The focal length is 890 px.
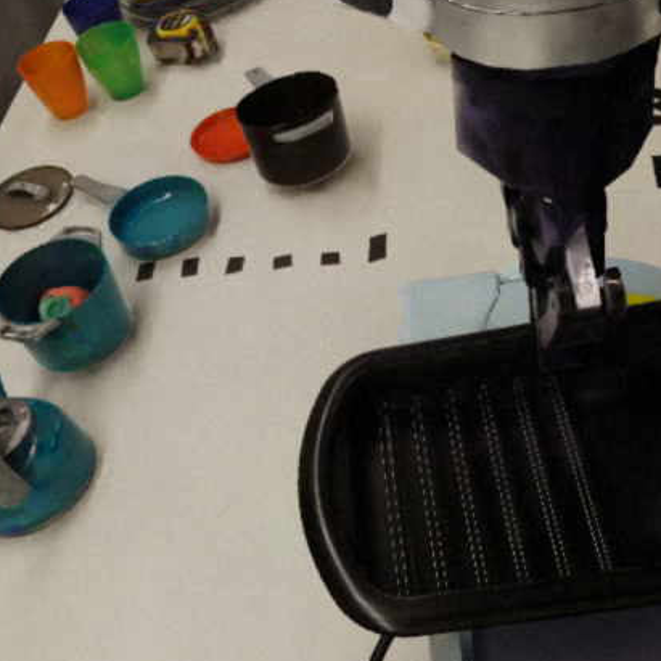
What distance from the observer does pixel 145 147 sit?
1.092 m

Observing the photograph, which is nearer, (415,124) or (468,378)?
(468,378)

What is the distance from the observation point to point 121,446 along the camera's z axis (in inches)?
31.06

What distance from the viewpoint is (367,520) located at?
41.3 centimetres

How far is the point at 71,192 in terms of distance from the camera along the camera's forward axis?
1.050 metres

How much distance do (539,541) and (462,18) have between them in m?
0.223

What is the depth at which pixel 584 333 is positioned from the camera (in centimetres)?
36.4

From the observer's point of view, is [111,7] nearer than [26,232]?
No

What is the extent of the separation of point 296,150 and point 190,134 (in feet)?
0.736

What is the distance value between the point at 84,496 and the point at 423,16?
57.3cm

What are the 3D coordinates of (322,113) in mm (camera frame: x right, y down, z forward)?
(-8, -221, 910)

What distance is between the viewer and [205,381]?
2.690ft

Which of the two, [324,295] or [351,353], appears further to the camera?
[324,295]

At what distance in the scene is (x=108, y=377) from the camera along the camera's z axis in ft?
2.782

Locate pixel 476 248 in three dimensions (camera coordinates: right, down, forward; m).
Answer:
(0.142, -0.080, 0.865)

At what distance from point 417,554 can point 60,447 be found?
1.419ft

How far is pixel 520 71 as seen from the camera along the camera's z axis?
307 mm
